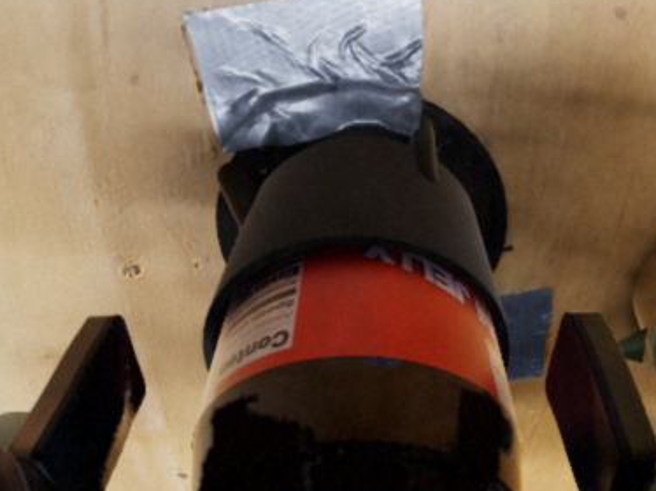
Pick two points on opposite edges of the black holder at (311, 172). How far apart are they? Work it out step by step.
Physical span ≈ 9.4 cm
Edges: (217, 195), (501, 180)
Apparent span = √((501 − 217)² + (195 − 180)²) = 284 px
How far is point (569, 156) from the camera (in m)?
0.180
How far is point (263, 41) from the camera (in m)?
0.159
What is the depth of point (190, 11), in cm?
15.3
